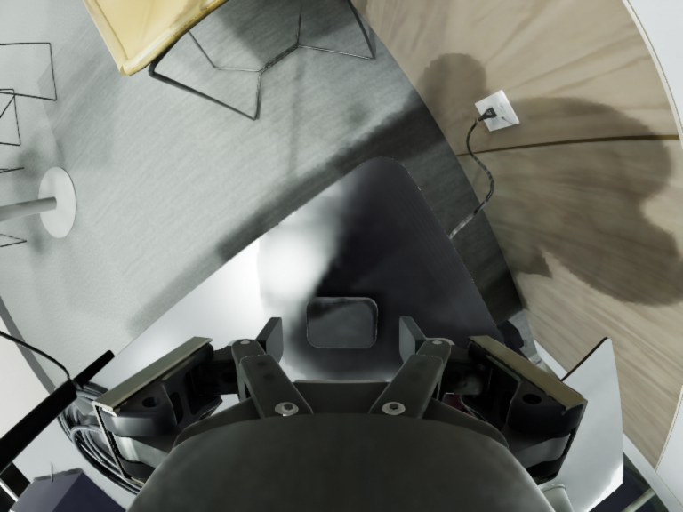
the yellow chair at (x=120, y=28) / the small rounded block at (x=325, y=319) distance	531 mm
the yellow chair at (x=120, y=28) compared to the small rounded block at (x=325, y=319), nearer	the small rounded block
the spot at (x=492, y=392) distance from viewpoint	109 mm
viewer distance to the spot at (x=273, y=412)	65 mm
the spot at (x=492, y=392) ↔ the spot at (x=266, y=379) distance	92 mm
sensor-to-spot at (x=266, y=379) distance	81 mm
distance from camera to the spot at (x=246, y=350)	109 mm
